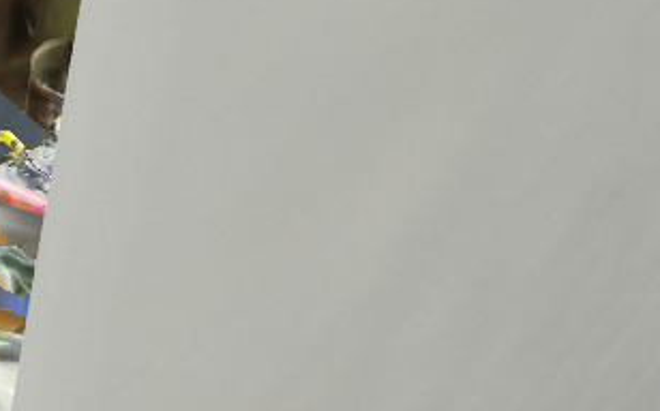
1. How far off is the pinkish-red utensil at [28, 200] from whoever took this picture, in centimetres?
199 centimeters
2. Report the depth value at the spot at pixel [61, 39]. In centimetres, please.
321 centimeters
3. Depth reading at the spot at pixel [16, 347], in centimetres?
161 centimeters
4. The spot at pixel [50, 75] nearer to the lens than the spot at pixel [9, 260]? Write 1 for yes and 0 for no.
0
